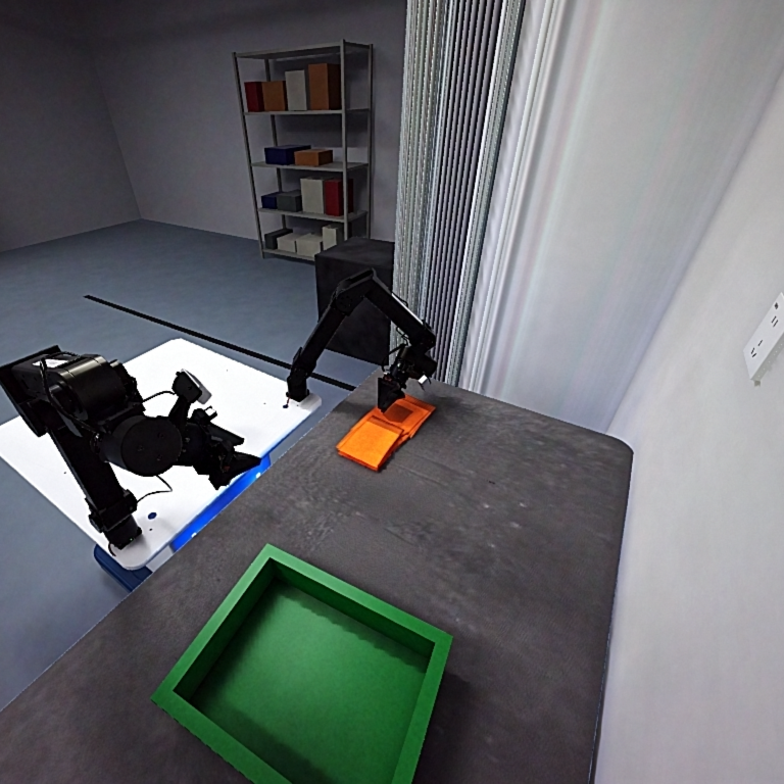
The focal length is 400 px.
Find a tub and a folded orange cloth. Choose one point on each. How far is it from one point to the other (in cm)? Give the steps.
Tub: pixel (306, 694), depth ~ 62.2 cm
Folded orange cloth: pixel (381, 442), depth ~ 105.4 cm
Difference across the image ~ 37.5 cm
Depth difference = 105.4 - 62.2 = 43.2 cm
Total distance = sqrt(difference across the image**2 + depth difference**2) = sqrt(37.5**2 + 43.2**2) = 57.2 cm
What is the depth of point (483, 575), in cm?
77.5
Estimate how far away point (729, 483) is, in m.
0.48
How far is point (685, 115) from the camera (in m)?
1.08
